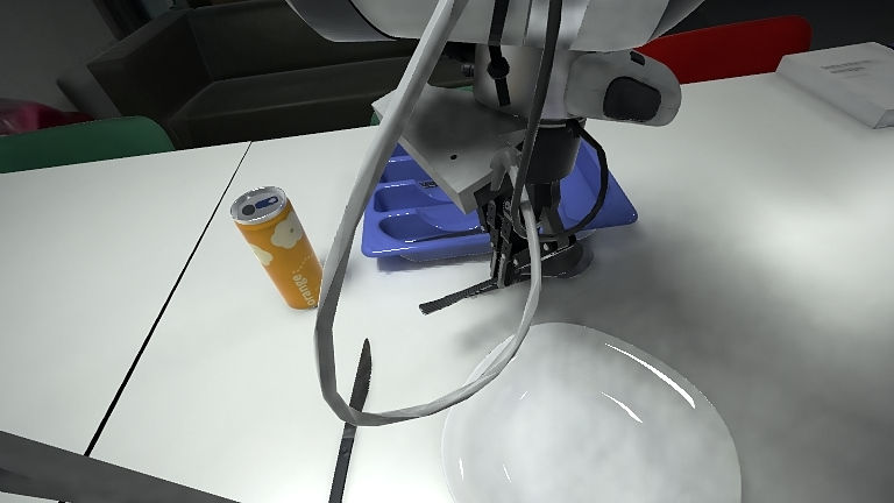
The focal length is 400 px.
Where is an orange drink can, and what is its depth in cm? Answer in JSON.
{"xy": [271, 227], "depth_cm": 39.4}
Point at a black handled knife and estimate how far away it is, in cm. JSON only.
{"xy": [340, 467], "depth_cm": 35.3}
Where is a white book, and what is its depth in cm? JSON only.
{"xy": [864, 76], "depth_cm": 68.5}
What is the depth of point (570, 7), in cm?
13.6
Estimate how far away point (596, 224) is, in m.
0.48
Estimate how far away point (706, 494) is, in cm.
29.0
